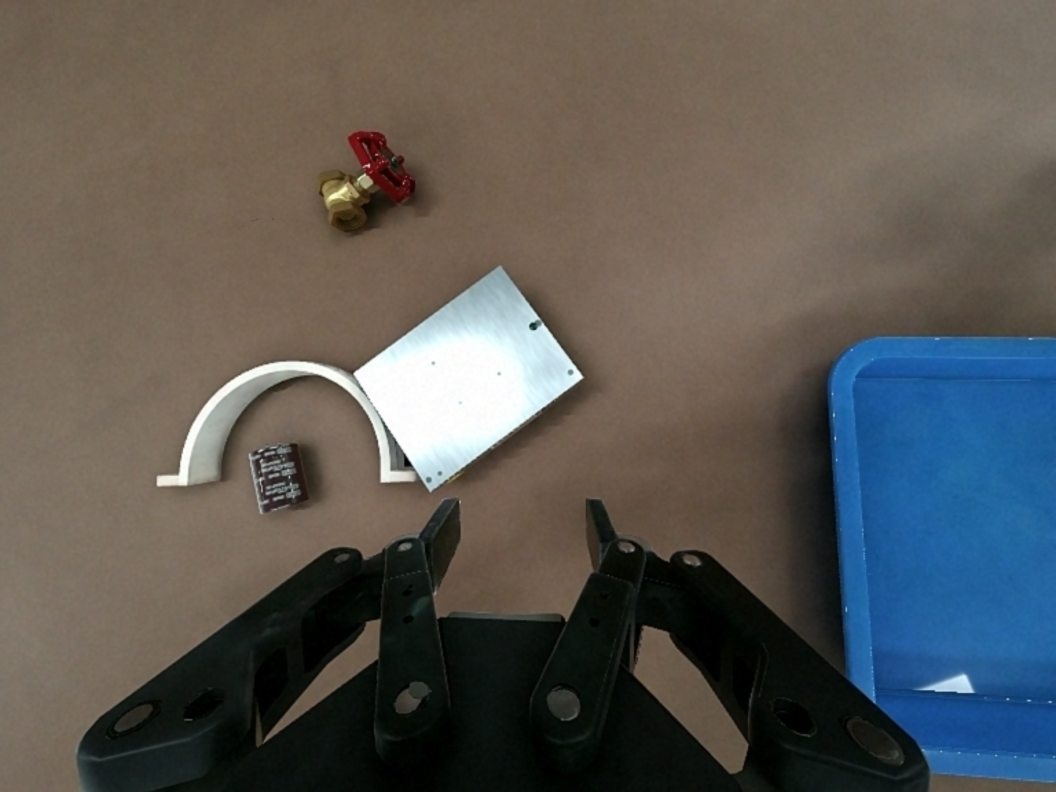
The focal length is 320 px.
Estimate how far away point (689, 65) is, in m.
0.28
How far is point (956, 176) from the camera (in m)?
0.26
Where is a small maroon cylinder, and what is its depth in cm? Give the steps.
Pixel: (289, 475)
Edge pixels: (273, 446), (285, 507)
Size in pixels = sqrt((285 - 273)^2 + (507 - 446)^2) = 62 px
Physical size: about 4.5 cm
Distance from the camera = focal length * physical size / size in pixels = 320 * 4.5 / 62 = 23.2 cm
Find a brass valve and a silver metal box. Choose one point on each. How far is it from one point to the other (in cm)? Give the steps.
Brass valve: at (349, 219), depth: about 27.4 cm
Silver metal box: at (417, 384), depth: about 22.3 cm
Offset in the image plane: about 16.0 cm
Depth offset = 27.4 - 22.3 = 5.1 cm
Total distance = sqrt(offset in the image plane^2 + depth offset^2) = sqrt(16.0^2 + 5.1^2) = 16.8 cm
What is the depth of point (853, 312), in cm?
25.1
